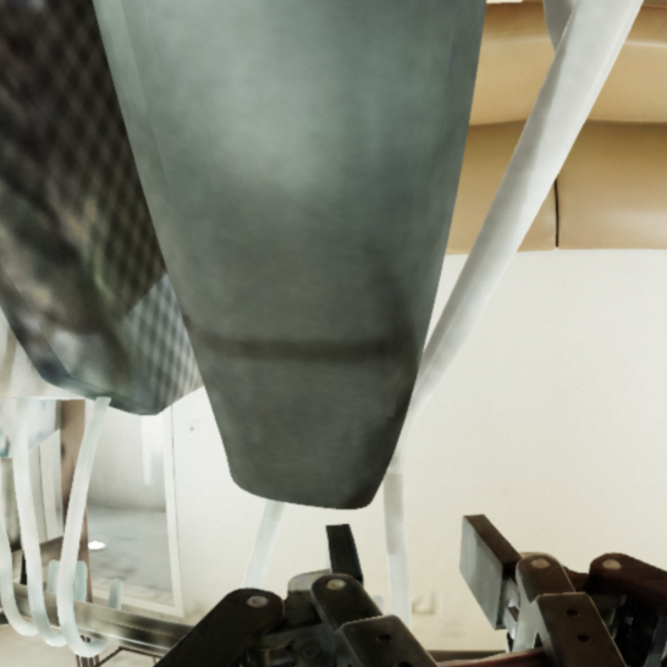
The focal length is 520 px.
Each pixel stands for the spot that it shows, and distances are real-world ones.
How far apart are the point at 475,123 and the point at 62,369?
176.4 centimetres

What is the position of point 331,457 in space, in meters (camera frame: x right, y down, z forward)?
(0.000, 0.023, 0.096)

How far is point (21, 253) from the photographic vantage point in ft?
0.495

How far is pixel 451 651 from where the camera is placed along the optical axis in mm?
166

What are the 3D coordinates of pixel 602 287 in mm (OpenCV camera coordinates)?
(1028, -191, 1791)

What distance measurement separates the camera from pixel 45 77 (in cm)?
15.5

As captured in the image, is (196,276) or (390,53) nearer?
(390,53)

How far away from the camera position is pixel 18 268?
5.95 inches

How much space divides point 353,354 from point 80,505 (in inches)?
7.35

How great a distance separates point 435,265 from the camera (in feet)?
0.203

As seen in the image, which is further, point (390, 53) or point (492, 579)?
point (492, 579)

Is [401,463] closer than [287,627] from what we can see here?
No

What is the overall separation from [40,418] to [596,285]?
6.345 feet

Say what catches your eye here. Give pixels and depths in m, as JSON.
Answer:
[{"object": "dark gray garment", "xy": [314, 244], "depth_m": 0.052}]

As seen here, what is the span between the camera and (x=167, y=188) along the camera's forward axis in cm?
4.9

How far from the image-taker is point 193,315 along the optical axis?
0.068 metres

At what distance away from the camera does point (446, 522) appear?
1.862 m

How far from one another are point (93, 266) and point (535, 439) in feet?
6.136
